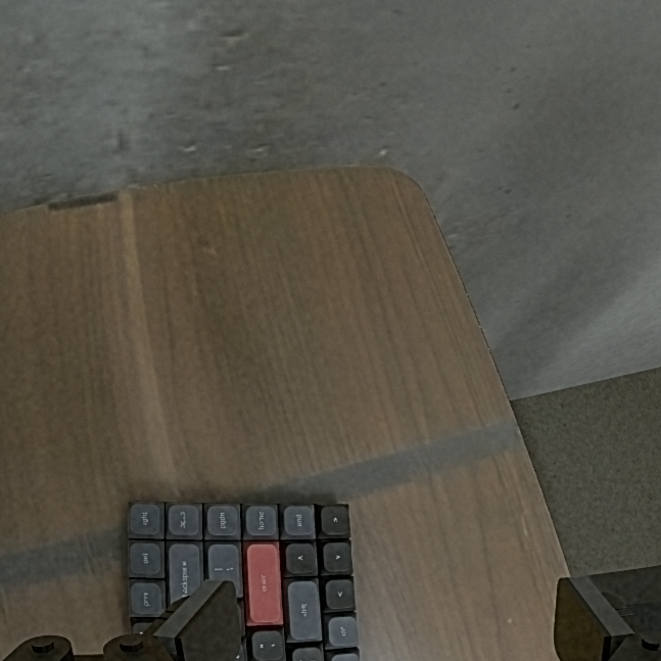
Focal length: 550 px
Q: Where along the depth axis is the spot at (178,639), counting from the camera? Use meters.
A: 0.096 meters
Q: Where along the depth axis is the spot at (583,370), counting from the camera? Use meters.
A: 1.289 meters
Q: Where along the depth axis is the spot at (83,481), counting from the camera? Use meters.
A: 0.264 meters
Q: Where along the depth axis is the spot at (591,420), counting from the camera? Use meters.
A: 1.411 meters
